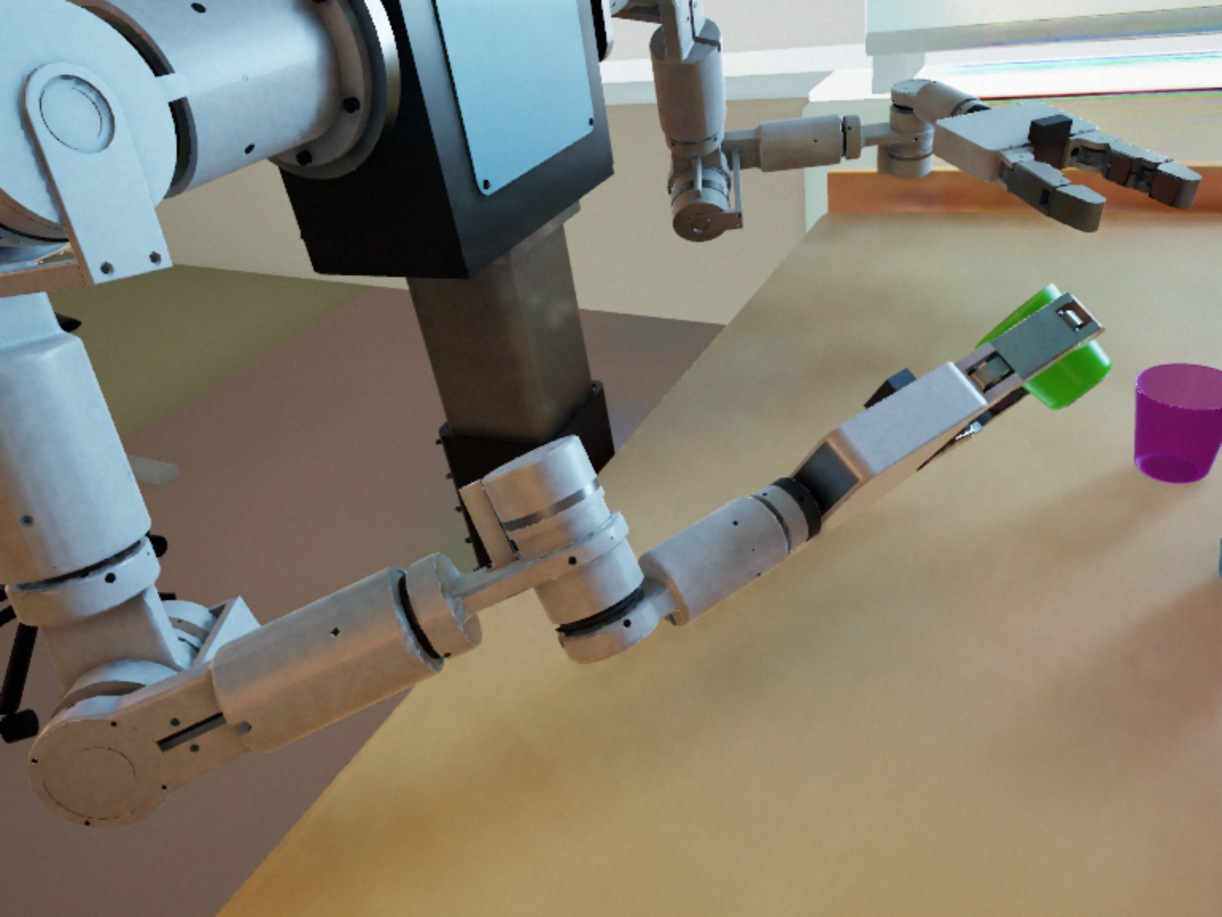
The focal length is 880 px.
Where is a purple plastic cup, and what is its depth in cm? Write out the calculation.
Pixel: (1190, 398)
Edge pixels: (1178, 362), (1178, 483)
Apparent size = 483 − 362 = 121 px
True size ≈ 10.5 cm
Depth = focal length × true size ÷ apparent size = 880 × 10.5 ÷ 121 = 76.4 cm
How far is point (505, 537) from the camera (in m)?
0.540
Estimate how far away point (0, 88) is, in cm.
37.9
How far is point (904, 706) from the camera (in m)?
0.602
